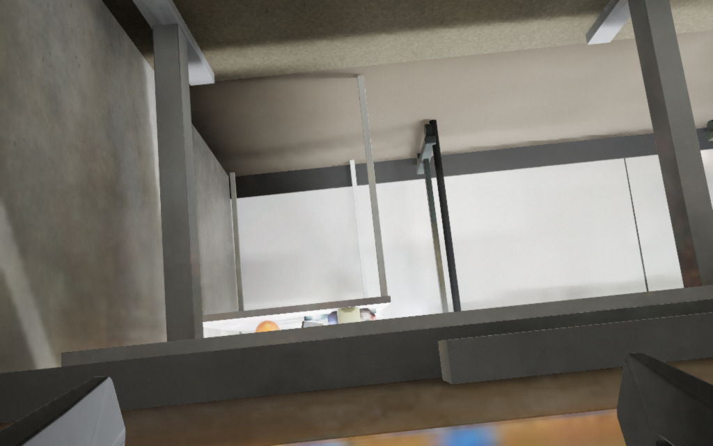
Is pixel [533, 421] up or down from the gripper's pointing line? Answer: down
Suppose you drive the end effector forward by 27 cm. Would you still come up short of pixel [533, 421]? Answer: no
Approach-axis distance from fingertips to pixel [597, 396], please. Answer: about 18.4 cm
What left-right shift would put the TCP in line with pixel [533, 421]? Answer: 8.0 cm to the right
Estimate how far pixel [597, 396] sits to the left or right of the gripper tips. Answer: 13.1 cm to the right
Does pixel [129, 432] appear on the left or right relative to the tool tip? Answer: left
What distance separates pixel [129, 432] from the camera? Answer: about 42.4 cm
